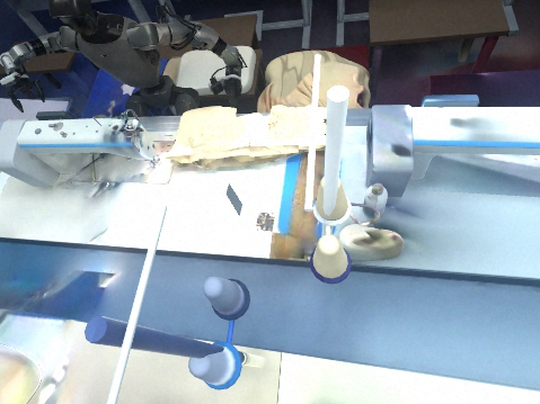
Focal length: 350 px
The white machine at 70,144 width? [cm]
Approximately 10.8 cm.
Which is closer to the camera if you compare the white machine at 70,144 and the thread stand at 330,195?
The thread stand, by the look of it.
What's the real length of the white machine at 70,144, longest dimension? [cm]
Around 45.3 cm, longest side.
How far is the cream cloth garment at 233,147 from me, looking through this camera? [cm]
Roughly 110.2 cm.
